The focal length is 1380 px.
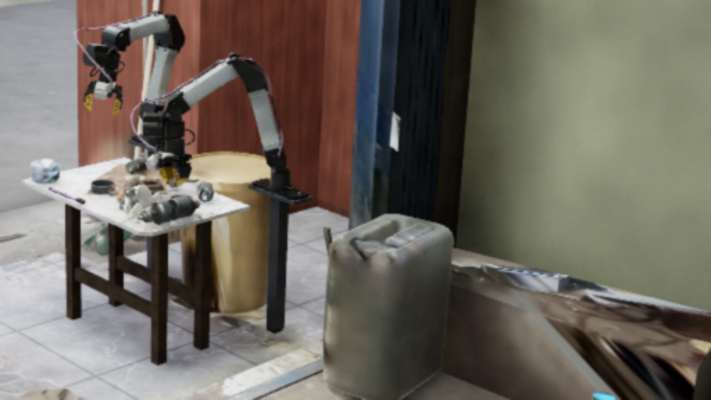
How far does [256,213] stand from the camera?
4.502 meters

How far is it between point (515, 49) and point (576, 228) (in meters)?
0.558

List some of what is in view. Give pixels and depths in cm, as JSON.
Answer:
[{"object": "grey jerry can", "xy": [370, 318], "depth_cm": 374.0}, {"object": "motor armature assembly", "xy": [186, 204], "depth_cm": 404.4}, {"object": "pale metal housing", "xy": [142, 202], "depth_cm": 405.7}, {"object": "round translucent container", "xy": [39, 170], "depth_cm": 427.6}]

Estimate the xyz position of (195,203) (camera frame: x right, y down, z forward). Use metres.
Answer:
(-0.475, 0.010, 4.076)

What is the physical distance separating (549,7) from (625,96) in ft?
1.148

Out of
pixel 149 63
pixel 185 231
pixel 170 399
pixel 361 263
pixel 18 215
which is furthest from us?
pixel 18 215

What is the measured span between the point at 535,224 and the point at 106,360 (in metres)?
1.372

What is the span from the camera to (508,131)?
4142 mm

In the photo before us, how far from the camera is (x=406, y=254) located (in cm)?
369.3

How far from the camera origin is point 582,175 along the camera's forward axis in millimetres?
3987

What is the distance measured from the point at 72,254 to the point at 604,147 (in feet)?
5.643

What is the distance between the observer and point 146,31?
14.876 ft

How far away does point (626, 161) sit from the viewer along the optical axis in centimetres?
387.2

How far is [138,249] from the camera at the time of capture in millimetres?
5279

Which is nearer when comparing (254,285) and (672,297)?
(672,297)

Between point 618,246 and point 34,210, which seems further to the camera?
point 34,210

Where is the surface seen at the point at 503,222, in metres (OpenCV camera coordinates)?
(0.454, 0.070, 4.228)

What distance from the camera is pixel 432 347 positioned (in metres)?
3.928
